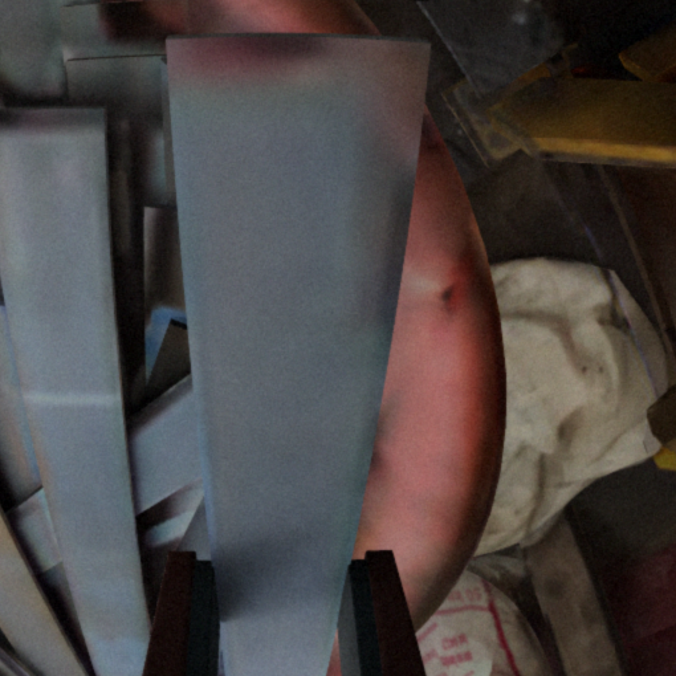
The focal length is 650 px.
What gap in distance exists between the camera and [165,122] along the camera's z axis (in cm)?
10.3

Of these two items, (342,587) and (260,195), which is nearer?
(260,195)

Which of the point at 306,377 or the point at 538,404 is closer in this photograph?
the point at 306,377

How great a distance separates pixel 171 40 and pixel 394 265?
3.0 cm

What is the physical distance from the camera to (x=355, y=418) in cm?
7.6

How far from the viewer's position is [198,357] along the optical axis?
0.068 m

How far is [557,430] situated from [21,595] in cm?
80.9

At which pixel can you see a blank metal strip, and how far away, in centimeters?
(245, 127), 5.3 centimeters

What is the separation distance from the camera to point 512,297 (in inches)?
29.96

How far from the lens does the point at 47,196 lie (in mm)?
99

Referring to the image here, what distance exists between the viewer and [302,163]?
0.183 feet

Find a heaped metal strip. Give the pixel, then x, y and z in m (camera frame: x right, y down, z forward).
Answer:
[55,247], at (-0.049, -0.017, 0.105)

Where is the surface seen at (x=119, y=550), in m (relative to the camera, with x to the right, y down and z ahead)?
(-0.055, 0.054, 0.151)

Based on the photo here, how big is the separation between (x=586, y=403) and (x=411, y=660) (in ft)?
2.755

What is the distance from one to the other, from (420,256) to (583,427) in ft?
2.704

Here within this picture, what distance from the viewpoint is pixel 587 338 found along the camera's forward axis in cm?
81.4

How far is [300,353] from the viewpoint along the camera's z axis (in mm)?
69

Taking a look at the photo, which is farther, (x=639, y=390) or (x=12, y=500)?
(x=639, y=390)

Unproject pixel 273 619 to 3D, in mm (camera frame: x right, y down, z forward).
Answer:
(-11, 49, 106)
